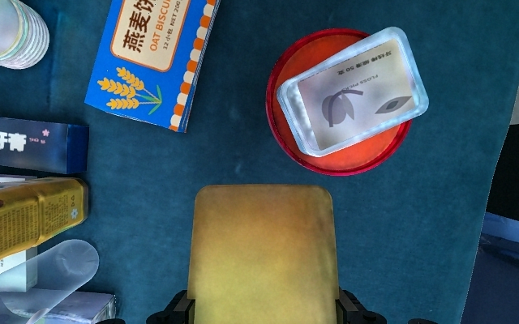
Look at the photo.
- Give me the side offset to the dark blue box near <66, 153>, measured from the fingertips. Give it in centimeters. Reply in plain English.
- The side-to-side move that centers the gripper on the dark blue box near <66, 153> is 20.9 cm left.
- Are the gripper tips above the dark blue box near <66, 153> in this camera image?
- No.
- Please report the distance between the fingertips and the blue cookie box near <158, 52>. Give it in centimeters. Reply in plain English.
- Distance from the claw tips to the blue cookie box near <158, 52> is estimated at 24.5 cm.
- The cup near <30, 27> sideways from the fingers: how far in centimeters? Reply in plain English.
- Laterally, the cup near <30, 27> lies away from the gripper tips by 24.4 cm left.
